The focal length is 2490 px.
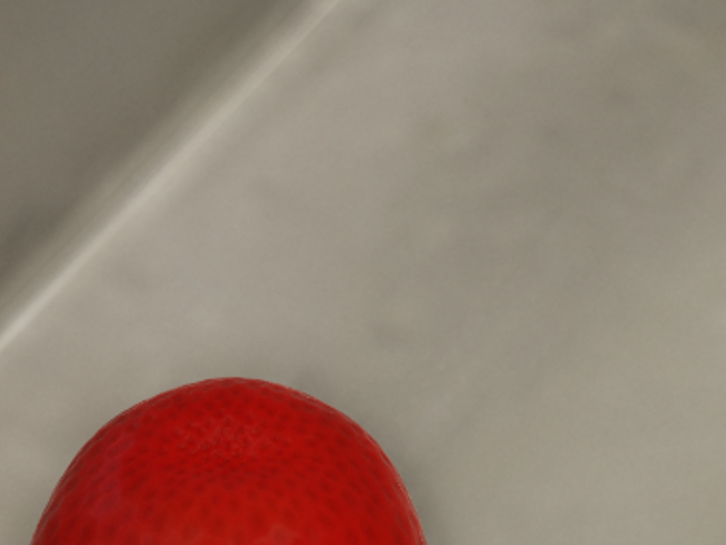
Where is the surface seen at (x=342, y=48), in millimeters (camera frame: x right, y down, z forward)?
(-3, -29, 328)

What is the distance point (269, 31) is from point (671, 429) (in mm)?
78

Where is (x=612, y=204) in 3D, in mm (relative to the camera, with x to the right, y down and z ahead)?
(31, -8, 311)

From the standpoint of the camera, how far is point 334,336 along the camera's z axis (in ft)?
0.975

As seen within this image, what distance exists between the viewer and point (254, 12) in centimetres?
32.1

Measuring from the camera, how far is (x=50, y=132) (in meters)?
0.291

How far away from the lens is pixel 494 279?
0.303 meters

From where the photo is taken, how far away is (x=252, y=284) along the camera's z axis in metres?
0.302

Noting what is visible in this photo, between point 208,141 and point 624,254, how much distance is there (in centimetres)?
5.5

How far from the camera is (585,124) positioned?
319 millimetres

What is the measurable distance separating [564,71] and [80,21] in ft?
0.228

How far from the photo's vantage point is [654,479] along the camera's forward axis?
0.284 meters

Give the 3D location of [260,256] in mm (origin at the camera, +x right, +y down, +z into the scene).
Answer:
(-13, -2, 305)

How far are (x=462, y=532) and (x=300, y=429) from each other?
0.033m

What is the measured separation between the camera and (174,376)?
293 mm

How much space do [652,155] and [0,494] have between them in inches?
3.69

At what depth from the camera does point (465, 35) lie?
0.329m
